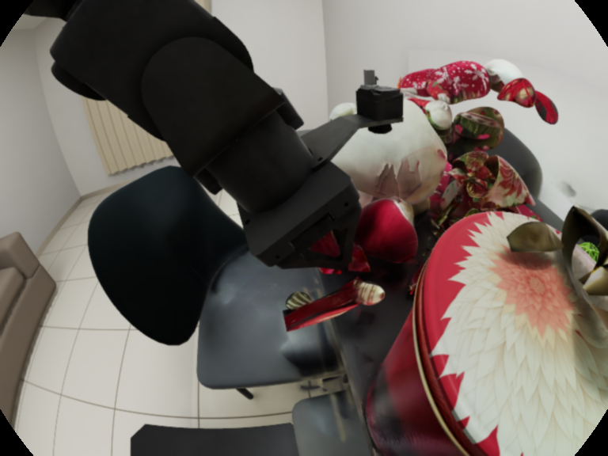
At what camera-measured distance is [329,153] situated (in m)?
0.136

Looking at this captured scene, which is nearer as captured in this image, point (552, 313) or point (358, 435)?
point (552, 313)

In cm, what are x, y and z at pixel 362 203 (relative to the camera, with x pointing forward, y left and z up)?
(33.9, -8.3, 3.6)

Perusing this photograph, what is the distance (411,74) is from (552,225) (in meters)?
0.456

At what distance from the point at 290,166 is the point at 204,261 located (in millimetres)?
572

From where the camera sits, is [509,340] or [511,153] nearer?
[509,340]

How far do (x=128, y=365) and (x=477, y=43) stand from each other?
200.3cm

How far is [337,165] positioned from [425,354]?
279 millimetres

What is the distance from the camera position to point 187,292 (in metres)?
0.542

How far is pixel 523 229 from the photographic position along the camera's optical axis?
0.297 ft

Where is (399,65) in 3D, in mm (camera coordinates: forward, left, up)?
(1022, -505, 862)

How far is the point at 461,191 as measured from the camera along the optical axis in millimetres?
355

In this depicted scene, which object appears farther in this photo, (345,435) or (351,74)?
(351,74)

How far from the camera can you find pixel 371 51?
124.1 cm

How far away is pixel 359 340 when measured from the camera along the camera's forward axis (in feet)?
0.783

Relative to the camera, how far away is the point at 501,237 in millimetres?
107

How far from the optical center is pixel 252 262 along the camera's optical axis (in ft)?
2.476
